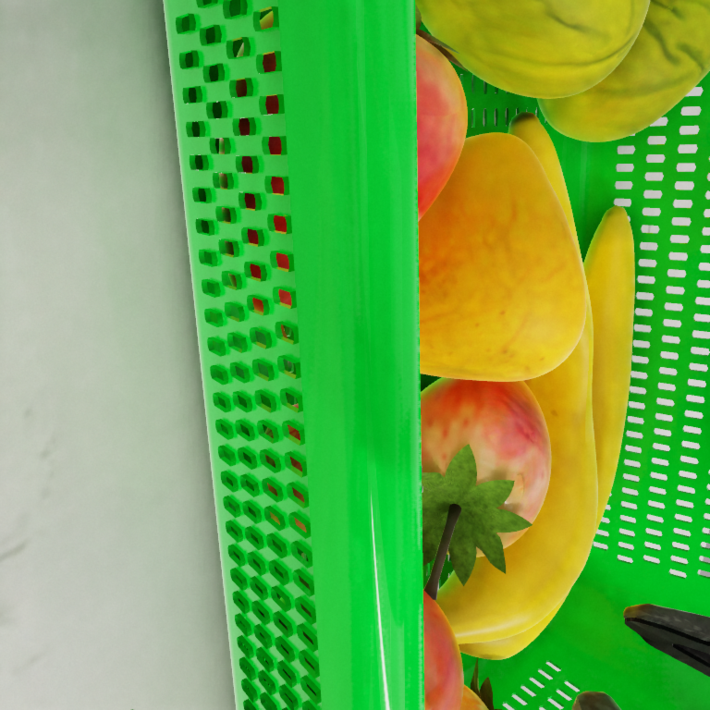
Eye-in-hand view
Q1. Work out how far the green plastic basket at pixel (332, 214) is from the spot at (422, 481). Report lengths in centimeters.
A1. Approximately 14.2 centimetres

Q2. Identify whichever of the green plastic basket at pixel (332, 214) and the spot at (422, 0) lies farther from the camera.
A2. The spot at (422, 0)

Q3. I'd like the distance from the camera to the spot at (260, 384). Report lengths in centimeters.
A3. Approximately 16.6 centimetres

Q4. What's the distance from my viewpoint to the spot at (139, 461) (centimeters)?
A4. Approximately 20.2 centimetres

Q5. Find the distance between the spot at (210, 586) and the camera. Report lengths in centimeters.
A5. Approximately 22.8 centimetres

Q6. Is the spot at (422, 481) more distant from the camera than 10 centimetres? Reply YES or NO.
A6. YES

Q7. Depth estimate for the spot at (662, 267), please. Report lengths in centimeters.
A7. Approximately 31.4 centimetres

